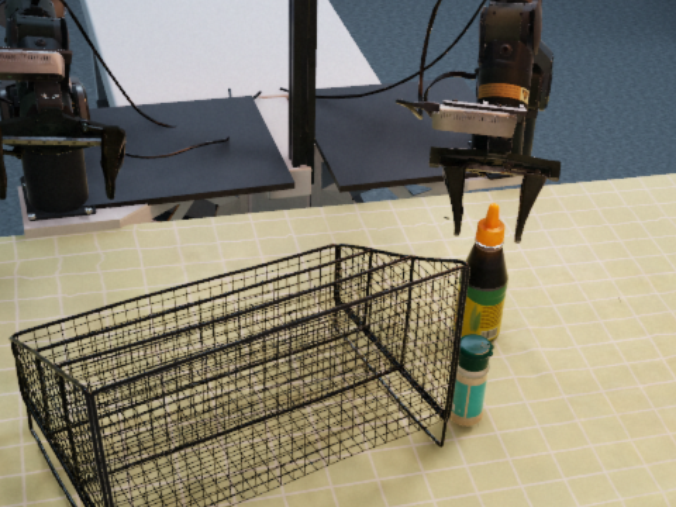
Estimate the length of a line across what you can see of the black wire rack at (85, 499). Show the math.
Actual size ~ 40.3 cm
Edges: (46, 462), (460, 341)
Size in pixels = sqrt((460 - 46)**2 + (462 - 341)**2) = 431 px
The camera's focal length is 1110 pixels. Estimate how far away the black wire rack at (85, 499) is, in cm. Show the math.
Depth = focal length * actual size / size in pixels = 1110 * 40.3 / 431 = 103.8 cm
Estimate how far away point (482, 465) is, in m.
1.154
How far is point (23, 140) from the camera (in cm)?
119.0
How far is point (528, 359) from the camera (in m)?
1.288
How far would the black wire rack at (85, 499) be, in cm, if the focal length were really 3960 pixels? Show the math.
Depth = focal length * actual size / size in pixels = 3960 * 40.3 / 431 = 370.3 cm
